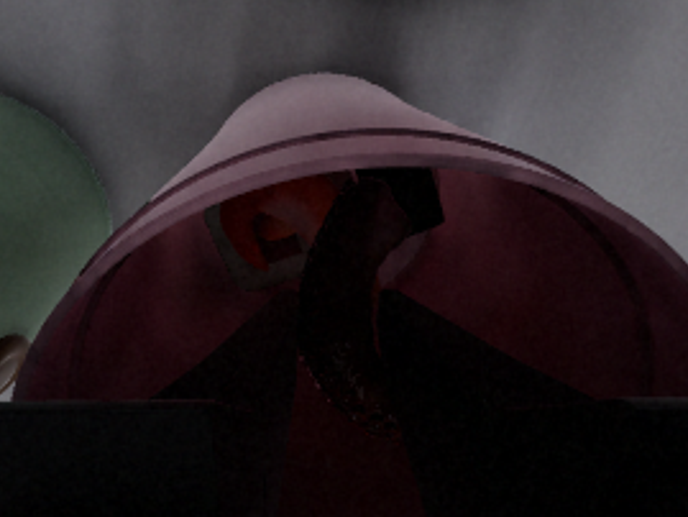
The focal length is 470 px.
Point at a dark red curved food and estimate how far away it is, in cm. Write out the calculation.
Pixel: (331, 310)
Edge pixels: (346, 417), (358, 179)
Size in pixels = sqrt((358 - 346)**2 + (417 - 179)**2) = 238 px
True size ~ 5.5 cm
Distance = focal length * true size / size in pixels = 470 * 5.5 / 238 = 10.9 cm
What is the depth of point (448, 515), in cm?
7.4
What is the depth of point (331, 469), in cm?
13.6
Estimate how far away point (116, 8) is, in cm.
18.0
